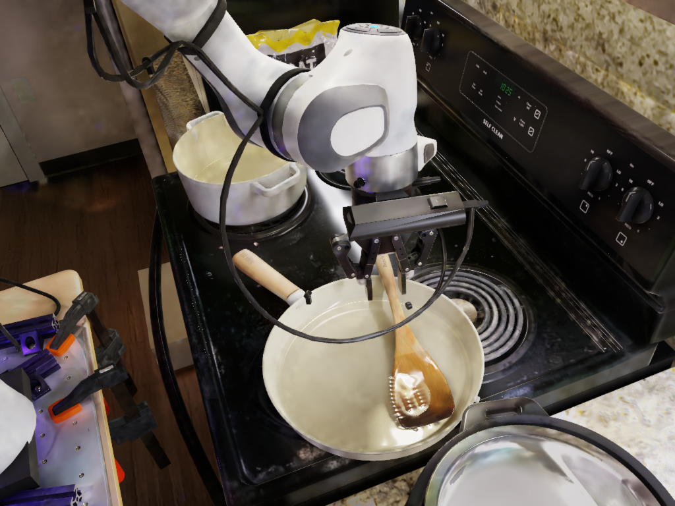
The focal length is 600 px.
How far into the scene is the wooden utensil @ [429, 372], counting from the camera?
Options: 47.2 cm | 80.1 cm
80.1 cm
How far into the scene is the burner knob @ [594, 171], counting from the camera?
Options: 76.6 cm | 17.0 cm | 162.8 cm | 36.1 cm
76.6 cm
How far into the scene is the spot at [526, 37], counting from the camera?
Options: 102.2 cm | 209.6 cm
102.2 cm
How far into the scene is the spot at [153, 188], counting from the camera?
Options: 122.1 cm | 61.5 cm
122.1 cm
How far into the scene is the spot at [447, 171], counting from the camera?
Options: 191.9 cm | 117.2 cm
117.2 cm
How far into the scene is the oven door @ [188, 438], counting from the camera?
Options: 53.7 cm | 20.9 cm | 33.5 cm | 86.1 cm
86.1 cm
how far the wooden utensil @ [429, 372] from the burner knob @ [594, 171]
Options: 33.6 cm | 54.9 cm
33.6 cm
